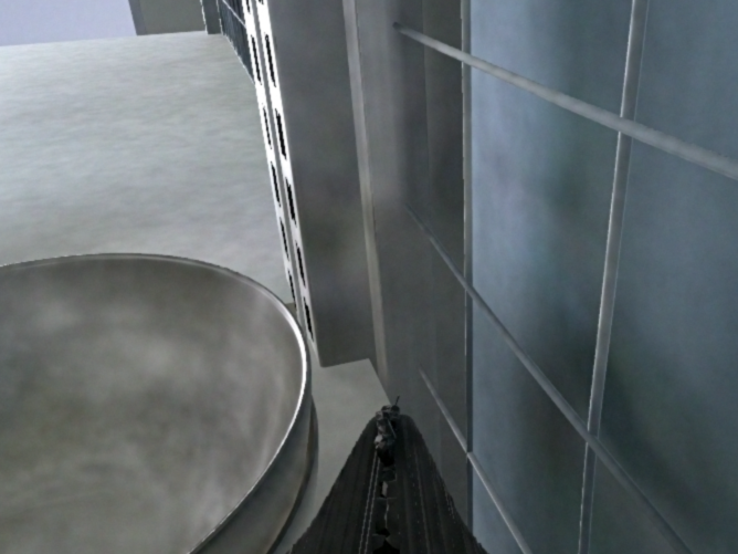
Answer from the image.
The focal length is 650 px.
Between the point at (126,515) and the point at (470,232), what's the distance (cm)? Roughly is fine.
roughly 11 cm
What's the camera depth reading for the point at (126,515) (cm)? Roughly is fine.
roughly 16 cm
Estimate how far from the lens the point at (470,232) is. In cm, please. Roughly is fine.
roughly 16 cm
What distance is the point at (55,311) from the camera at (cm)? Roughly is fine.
roughly 18 cm
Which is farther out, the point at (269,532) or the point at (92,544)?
the point at (92,544)
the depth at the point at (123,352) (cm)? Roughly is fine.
roughly 19 cm
